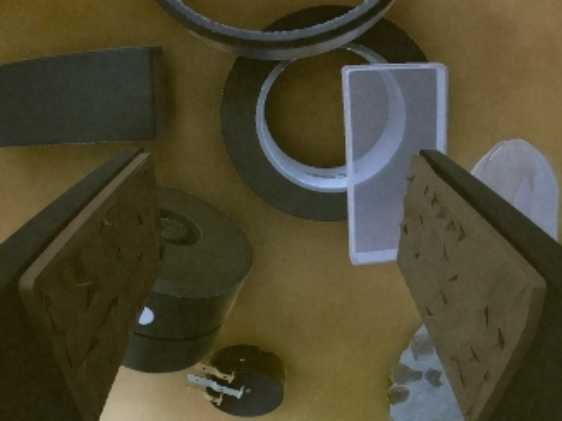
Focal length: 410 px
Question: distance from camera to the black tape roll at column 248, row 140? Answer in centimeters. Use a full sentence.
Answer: The depth of the black tape roll at column 248, row 140 is 12.2 centimeters.

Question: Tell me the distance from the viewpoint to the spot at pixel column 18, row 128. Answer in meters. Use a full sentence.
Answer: The spot at pixel column 18, row 128 sits 0.121 meters from the camera.

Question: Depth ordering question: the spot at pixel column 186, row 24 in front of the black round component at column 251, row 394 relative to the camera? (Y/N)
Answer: Y

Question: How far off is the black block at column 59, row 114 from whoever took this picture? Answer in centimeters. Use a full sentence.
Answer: The black block at column 59, row 114 lies at roughly 12.0 centimeters from the camera.

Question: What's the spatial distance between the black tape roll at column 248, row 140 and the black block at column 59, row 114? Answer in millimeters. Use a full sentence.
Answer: Between the black tape roll at column 248, row 140 and the black block at column 59, row 114, the distance is 65 millimeters.

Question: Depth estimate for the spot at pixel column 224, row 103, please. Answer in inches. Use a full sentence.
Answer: The distance between the lens and the spot at pixel column 224, row 103 is 4.6 inches.

